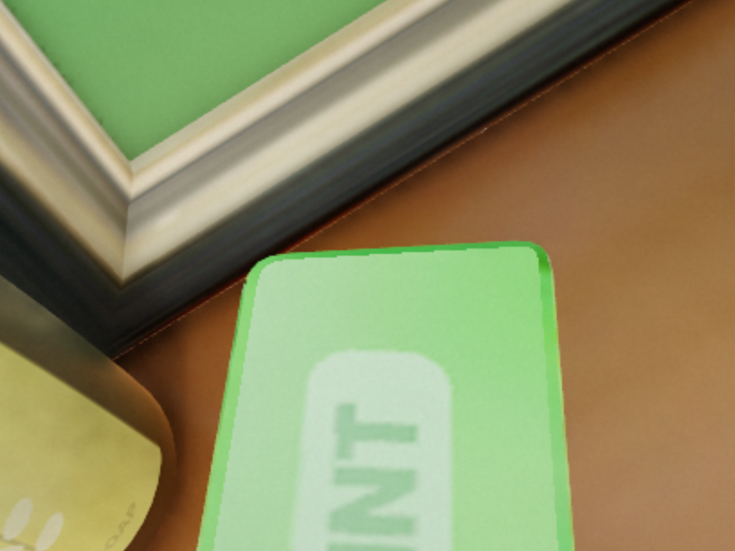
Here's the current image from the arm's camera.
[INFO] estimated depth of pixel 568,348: 28.7 cm
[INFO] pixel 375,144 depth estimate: 30.9 cm
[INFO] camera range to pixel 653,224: 29.8 cm
